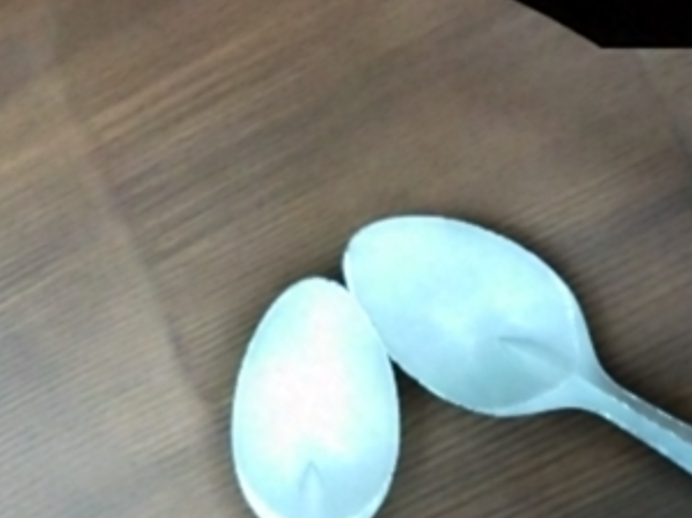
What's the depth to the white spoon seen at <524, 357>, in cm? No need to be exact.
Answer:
15 centimetres
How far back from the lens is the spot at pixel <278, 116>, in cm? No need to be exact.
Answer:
15 centimetres
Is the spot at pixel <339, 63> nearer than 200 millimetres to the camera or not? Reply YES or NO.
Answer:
YES
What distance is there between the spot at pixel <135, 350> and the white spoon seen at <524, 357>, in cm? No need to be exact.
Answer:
9 centimetres
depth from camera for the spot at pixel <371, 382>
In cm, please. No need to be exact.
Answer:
14 centimetres
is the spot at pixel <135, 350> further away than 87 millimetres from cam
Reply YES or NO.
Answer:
YES
